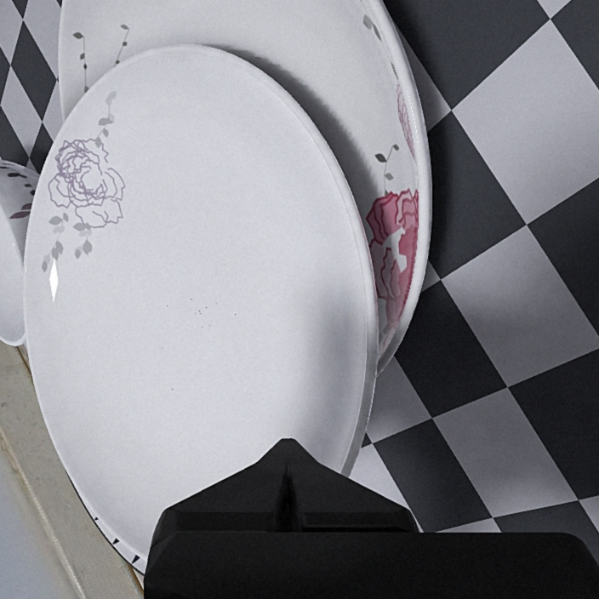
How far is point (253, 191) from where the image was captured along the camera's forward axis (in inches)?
10.25

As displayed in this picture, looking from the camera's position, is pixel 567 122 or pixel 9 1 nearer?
pixel 567 122

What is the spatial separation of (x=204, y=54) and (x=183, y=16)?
0.141 ft

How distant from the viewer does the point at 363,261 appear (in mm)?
199

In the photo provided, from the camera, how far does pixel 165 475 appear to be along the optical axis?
30.1 centimetres

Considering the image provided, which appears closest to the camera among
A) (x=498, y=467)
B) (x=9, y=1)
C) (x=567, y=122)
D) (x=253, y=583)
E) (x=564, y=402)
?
(x=253, y=583)

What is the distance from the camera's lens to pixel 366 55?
20.9cm

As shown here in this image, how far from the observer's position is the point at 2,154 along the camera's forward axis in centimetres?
46.9

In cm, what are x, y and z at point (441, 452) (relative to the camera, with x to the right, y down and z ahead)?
(5.7, 6.2, 26.2)

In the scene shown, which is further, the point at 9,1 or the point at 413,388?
the point at 9,1

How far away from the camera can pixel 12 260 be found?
443mm

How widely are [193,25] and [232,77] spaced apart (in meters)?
0.045

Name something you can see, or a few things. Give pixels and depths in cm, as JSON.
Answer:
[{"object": "white plate", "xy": [136, 216], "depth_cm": 31.0}]

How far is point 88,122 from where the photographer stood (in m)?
0.298

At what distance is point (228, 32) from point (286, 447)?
17.0 centimetres

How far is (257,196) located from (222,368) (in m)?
0.075

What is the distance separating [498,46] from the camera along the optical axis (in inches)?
7.71

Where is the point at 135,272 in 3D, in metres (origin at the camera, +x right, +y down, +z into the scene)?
(-0.079, -0.013, 0.313)
